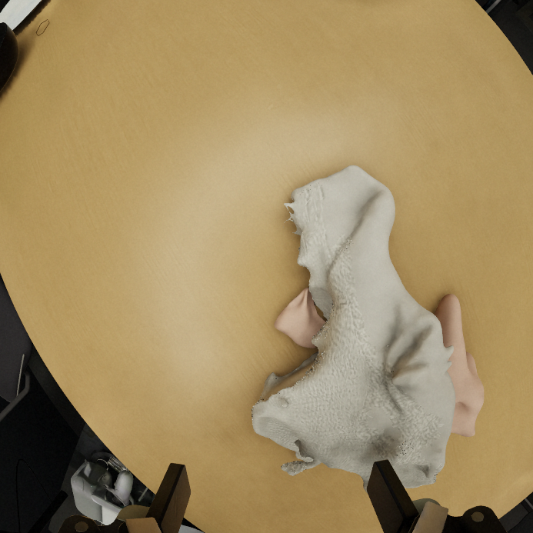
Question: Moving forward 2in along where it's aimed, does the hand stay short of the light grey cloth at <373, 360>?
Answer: yes

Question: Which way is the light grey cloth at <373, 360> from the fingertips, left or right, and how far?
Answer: 2.9in to the right, approximately.

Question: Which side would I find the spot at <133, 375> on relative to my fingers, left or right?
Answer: Should be left.

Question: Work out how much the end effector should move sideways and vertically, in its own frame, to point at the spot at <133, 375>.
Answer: The gripper should go 6.7in to the left and 1.6in down.

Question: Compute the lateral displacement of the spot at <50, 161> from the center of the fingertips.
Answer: My estimate is 11.5in to the left.

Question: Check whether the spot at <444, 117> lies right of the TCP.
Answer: yes

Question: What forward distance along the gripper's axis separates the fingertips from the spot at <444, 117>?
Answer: About 5.7in along the axis.

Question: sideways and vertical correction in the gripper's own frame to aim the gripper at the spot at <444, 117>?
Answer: Go 8.0in to the right and 10.7in up.

